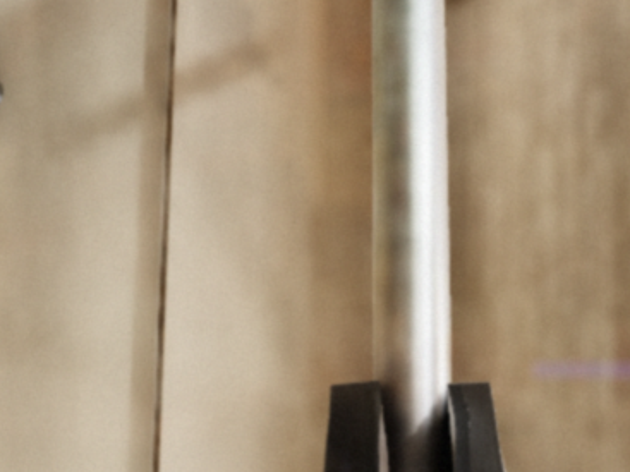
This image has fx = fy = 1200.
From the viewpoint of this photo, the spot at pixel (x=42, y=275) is 28 centimeters away.
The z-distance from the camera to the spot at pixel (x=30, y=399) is 27 centimeters.
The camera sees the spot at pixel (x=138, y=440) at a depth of 25 centimeters.
